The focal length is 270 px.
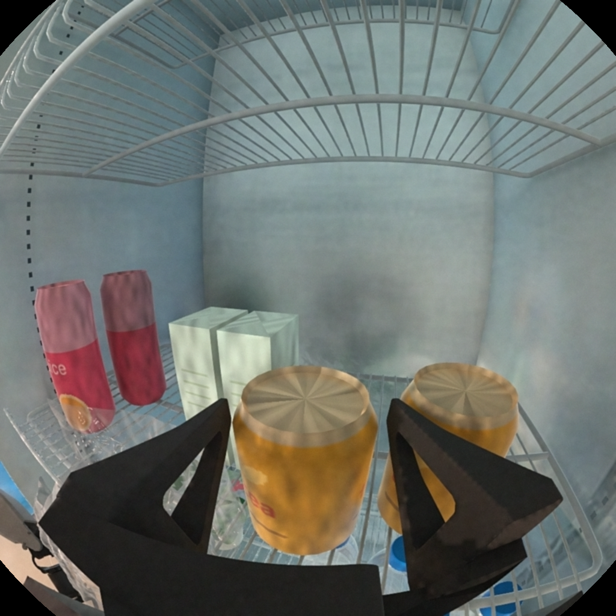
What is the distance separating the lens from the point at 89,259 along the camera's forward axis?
269 mm

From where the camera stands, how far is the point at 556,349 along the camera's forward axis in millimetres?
183

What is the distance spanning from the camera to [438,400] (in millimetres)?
103

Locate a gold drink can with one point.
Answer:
(302, 418)

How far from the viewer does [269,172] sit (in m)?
0.437

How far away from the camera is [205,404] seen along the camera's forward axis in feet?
0.522

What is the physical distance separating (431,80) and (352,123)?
6.73 inches

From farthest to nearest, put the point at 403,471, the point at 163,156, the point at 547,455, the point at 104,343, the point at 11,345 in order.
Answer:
the point at 163,156, the point at 104,343, the point at 11,345, the point at 547,455, the point at 403,471

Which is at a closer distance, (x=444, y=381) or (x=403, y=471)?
(x=403, y=471)

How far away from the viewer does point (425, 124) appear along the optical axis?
34.6cm

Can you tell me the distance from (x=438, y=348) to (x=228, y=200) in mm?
459

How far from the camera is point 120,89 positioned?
0.236m

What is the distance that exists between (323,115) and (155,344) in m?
0.431

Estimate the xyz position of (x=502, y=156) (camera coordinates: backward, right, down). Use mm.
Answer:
(-289, 286, -224)

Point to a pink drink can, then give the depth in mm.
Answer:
(74, 344), 156 mm

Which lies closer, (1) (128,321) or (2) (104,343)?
(1) (128,321)

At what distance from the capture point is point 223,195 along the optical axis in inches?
18.50

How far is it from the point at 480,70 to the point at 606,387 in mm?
504

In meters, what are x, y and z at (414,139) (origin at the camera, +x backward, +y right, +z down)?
(-0.201, 0.095, -0.151)
